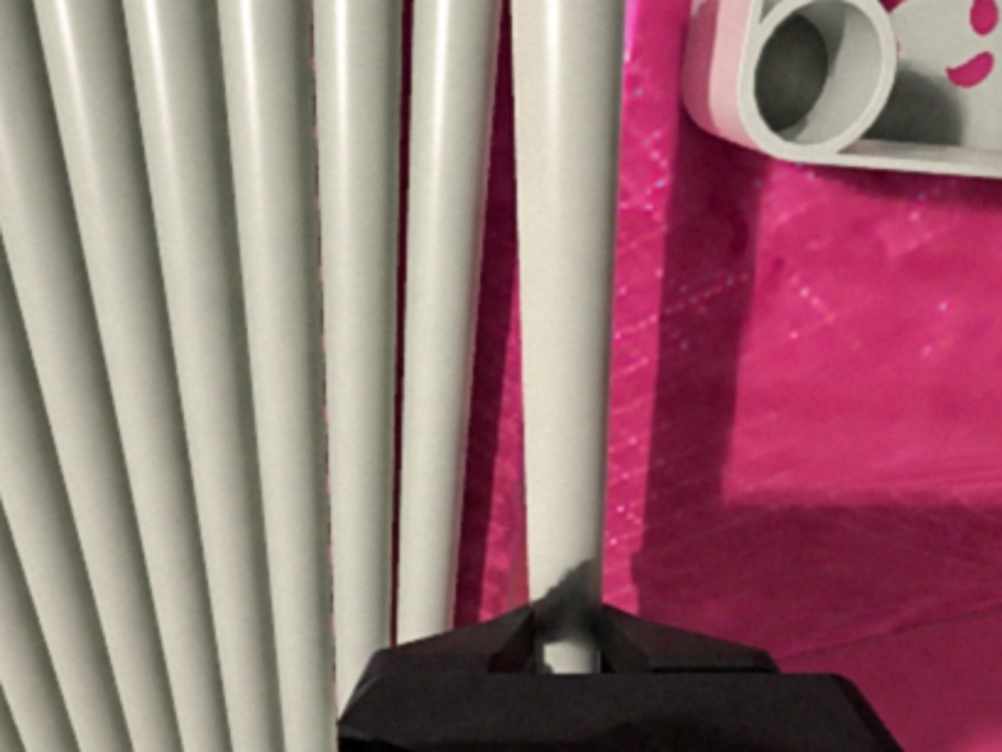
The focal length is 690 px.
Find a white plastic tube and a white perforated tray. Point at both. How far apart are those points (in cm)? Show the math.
White plastic tube: pixel (549, 37), depth ≈ 10.1 cm
White perforated tray: pixel (755, 6), depth ≈ 10.4 cm
Difference in the image plane ≈ 3.2 cm
Depth difference = 10.4 - 10.1 = 0.3 cm
Distance = √(difference in the image plane² + depth difference²) = √(3.2² + 0.3²) = 3.2 cm
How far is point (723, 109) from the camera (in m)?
0.12
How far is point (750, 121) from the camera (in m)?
0.11
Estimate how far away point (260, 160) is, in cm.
14.6
